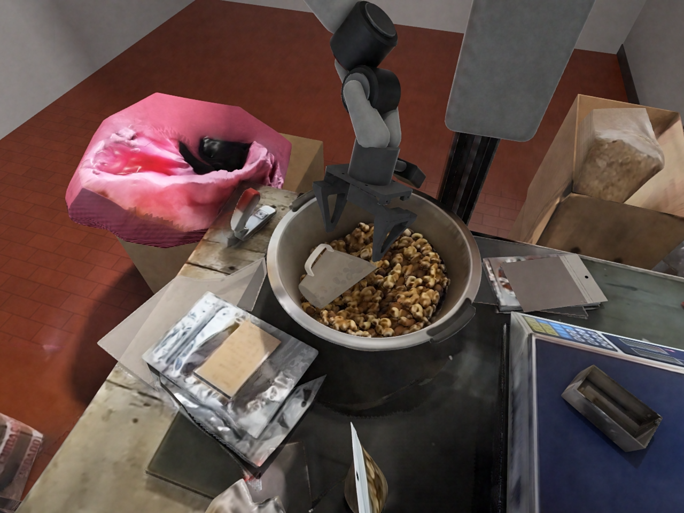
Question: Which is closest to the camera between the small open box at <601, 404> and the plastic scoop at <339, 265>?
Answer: small open box

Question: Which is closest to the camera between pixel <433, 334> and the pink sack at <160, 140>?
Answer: pixel <433, 334>

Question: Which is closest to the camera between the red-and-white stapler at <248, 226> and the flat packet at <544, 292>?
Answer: flat packet

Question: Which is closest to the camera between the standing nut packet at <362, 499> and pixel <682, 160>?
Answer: standing nut packet at <362, 499>

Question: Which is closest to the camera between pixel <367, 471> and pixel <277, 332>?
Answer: pixel <367, 471>

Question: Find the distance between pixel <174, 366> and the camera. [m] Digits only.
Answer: 0.599

